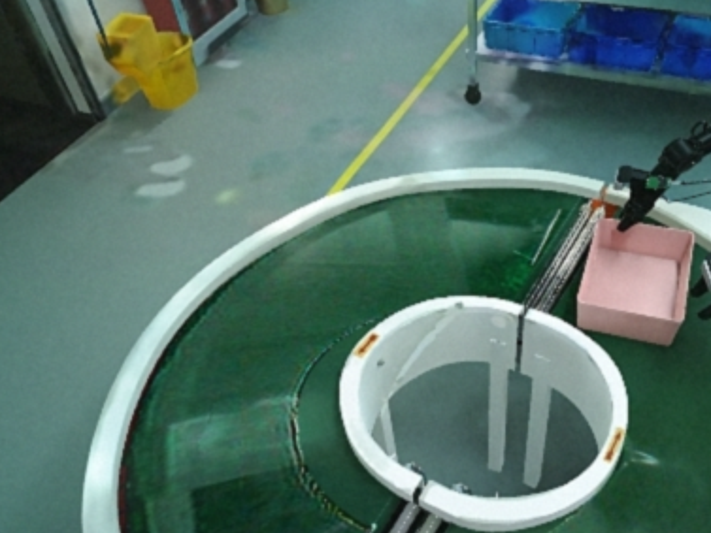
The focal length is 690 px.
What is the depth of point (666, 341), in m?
1.582
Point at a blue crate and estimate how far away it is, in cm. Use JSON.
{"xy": [687, 57], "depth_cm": 306.6}
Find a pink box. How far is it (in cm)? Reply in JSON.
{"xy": [619, 300], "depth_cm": 169.9}
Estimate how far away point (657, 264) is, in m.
1.770
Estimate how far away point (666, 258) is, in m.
1.778
